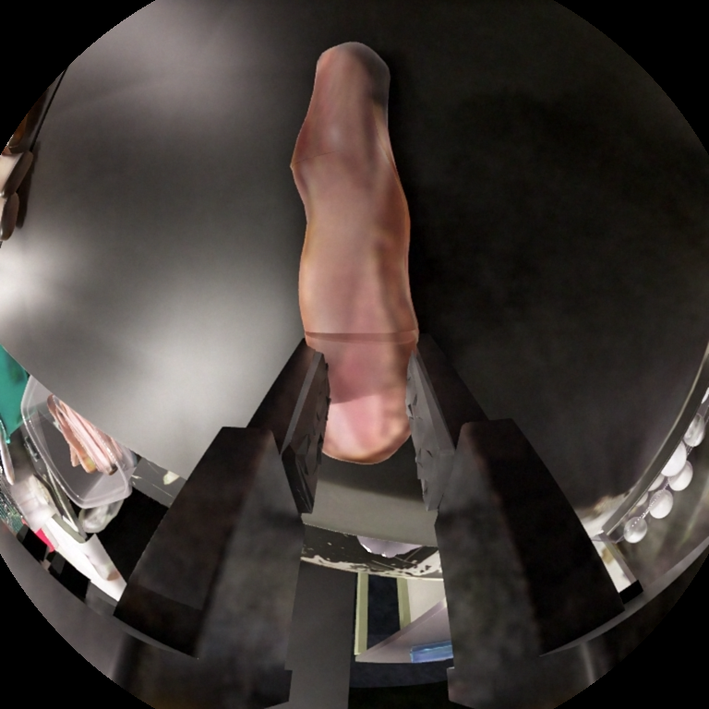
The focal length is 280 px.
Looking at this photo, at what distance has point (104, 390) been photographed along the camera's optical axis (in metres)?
0.105

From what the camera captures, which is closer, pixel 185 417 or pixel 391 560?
pixel 185 417

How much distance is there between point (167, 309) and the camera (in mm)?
88

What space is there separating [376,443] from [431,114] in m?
0.101

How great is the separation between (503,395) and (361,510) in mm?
81

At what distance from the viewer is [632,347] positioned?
8.1 centimetres

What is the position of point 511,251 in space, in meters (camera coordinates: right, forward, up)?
(0.050, 0.075, 0.033)

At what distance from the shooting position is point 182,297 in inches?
3.40

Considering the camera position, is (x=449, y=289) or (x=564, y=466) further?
(x=564, y=466)

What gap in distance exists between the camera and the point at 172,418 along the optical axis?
0.106 metres

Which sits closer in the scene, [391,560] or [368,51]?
[368,51]

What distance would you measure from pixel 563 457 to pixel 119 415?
0.740 ft

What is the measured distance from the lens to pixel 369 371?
62mm

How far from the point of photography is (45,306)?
0.091m

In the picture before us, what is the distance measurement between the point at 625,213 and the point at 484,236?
71mm

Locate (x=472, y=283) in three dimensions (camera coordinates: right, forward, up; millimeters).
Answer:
(36, 80, 22)

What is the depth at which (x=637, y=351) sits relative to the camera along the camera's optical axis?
3.21 inches
